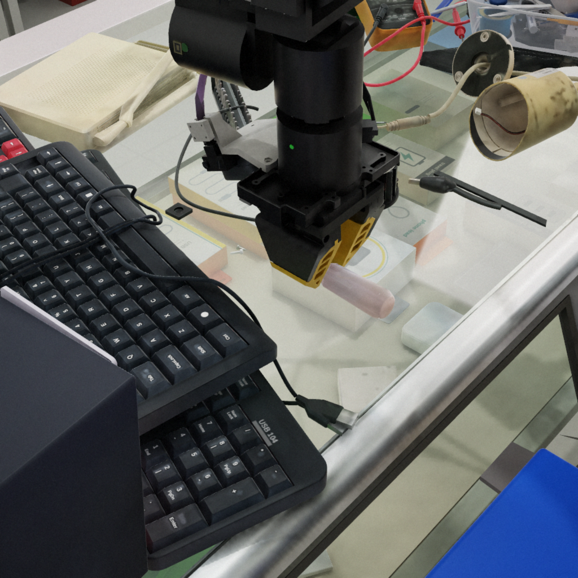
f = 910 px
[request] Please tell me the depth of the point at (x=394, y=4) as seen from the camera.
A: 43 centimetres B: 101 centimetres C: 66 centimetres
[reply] B
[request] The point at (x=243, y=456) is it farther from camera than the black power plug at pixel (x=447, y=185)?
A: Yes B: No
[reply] B
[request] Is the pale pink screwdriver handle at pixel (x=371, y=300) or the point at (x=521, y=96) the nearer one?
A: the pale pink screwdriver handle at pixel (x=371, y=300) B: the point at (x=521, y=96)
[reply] A
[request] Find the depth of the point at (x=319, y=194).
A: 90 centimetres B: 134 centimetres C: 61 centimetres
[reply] C
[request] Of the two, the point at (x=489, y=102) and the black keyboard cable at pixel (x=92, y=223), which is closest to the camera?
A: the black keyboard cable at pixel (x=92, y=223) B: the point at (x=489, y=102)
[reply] A
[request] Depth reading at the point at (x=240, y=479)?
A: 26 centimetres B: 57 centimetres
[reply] B
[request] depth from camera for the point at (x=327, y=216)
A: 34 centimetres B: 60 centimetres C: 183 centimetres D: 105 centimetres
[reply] B
